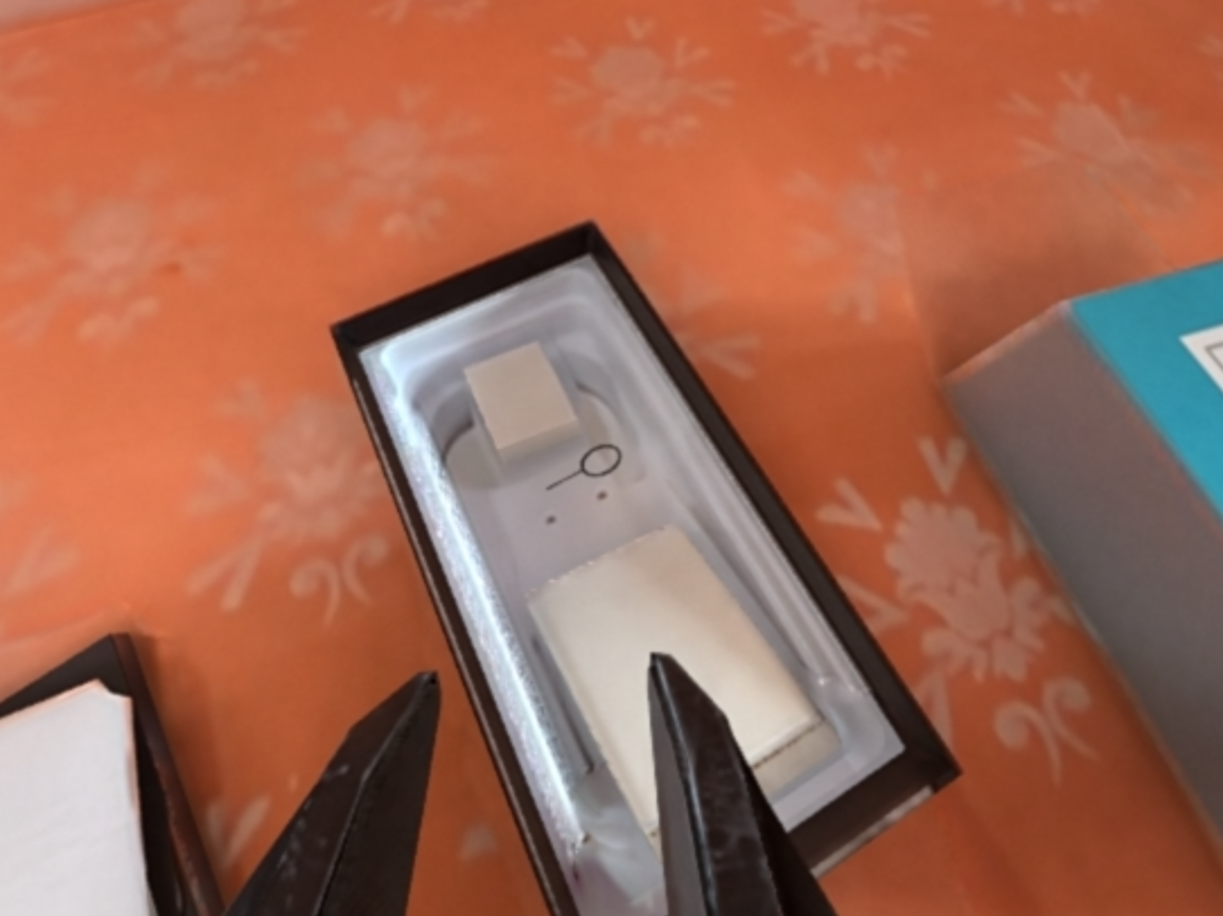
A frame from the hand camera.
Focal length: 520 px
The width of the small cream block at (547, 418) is 2.8 centimetres.
